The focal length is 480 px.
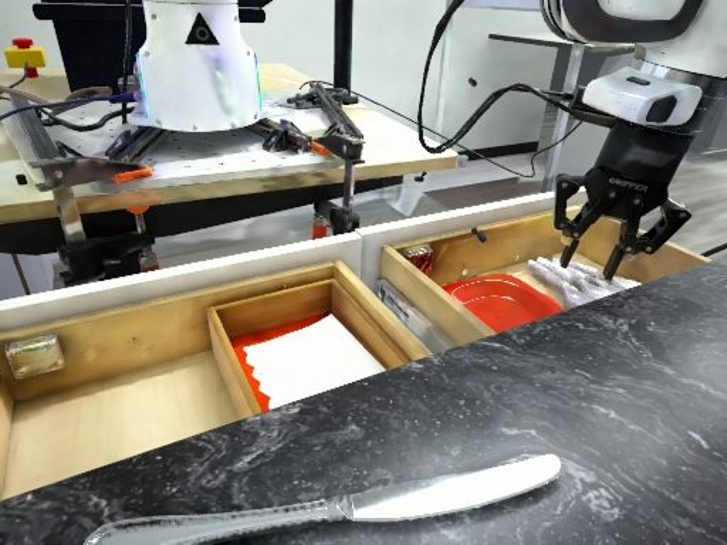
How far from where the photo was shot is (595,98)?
1.454 ft

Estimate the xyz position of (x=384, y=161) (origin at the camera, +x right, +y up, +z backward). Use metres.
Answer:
(0.028, 0.154, -0.668)

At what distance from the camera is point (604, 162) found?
0.499 metres

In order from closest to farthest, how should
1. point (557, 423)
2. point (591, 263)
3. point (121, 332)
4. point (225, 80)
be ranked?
point (557, 423), point (121, 332), point (225, 80), point (591, 263)

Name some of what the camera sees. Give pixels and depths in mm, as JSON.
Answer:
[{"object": "silver knife", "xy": [453, 488], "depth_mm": 239}, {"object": "wooden box", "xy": [335, 301], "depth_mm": 592}]

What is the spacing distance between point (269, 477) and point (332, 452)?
1.42 inches

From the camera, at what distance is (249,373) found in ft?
1.693

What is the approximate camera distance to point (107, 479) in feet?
0.804

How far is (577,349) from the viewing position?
0.347m

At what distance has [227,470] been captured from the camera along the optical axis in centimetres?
25.1

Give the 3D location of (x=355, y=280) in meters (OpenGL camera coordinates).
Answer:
(-0.009, -0.009, -0.568)

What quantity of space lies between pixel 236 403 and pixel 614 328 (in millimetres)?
346

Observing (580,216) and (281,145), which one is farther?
(281,145)

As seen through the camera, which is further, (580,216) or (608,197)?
(580,216)

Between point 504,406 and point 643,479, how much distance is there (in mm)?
78

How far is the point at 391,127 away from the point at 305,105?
0.562ft

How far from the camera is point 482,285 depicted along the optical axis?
0.682 metres

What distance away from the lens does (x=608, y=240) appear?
75.6 centimetres
